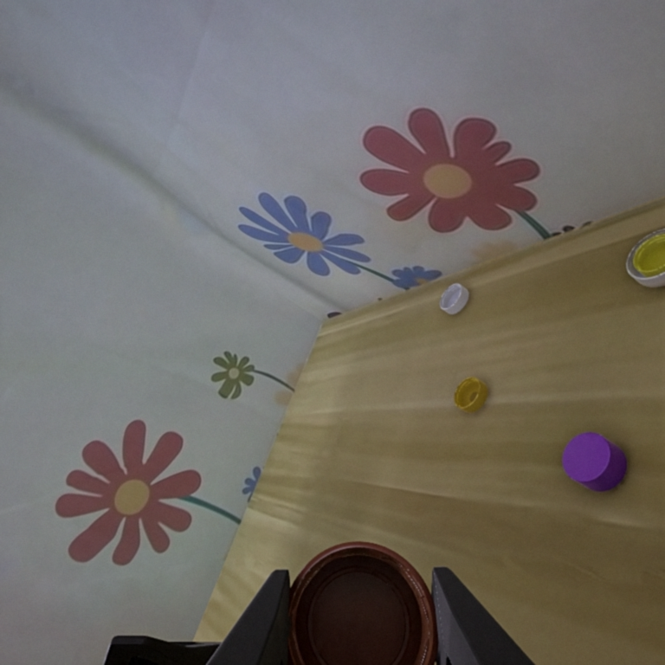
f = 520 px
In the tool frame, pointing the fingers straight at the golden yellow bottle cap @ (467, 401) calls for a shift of 0.107 m to the right and 0.121 m down.
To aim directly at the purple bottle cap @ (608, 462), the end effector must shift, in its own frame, down.
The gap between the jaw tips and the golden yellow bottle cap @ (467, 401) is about 0.362 m.
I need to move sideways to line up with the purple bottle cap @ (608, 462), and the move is 0.150 m to the right.
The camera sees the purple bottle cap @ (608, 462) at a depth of 0.297 m.
